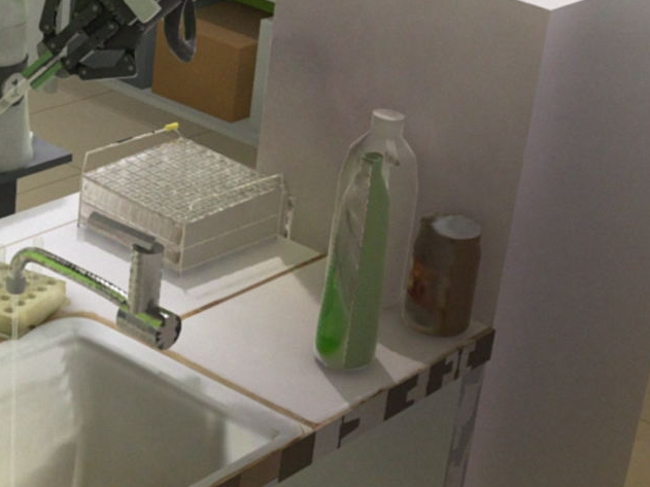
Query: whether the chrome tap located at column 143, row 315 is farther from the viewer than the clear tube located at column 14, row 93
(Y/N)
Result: N
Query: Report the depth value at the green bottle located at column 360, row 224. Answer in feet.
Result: Roughly 6.1 feet
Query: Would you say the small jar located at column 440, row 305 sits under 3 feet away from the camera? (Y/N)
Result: N
